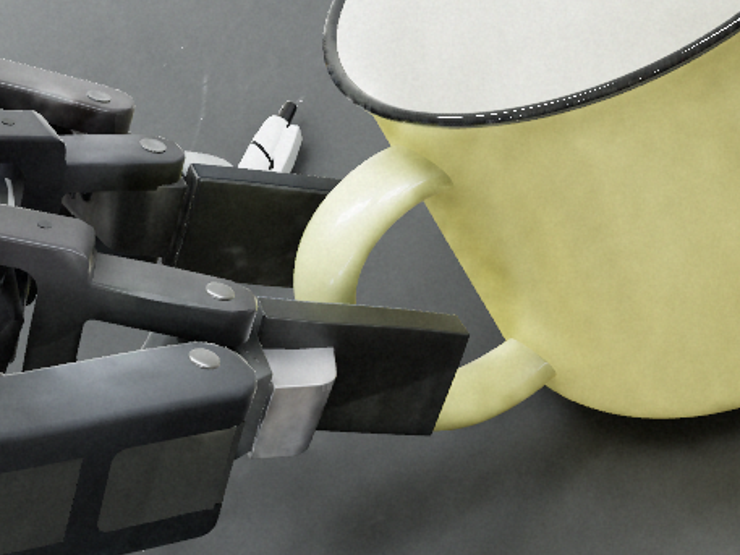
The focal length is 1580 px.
**Say the depth of the white pen near <284, 136>. In centimeters, please.**
43.5

**What's the distance from my viewpoint to the yellow cup near <646, 237>, in centimeters?**
27.3

**camera to the point at <483, 128> distance pls
In centimeters, please.**
25.9

**in the picture how much farther away the point at <344, 486> is than the point at <13, 300>
In centimeters, please.**
9.8

**Depth to the point at <290, 8>, please. In centimeters, please.**
50.2

**what is distance of the point at <465, 316> to the camera
In centimeters, please.**
36.1

**Give me the range from the camera to the point at <661, 7>. In centimeters, please.**
34.0

**Report the depth value at the point at <112, 445>. In centimeters, please.**
21.1

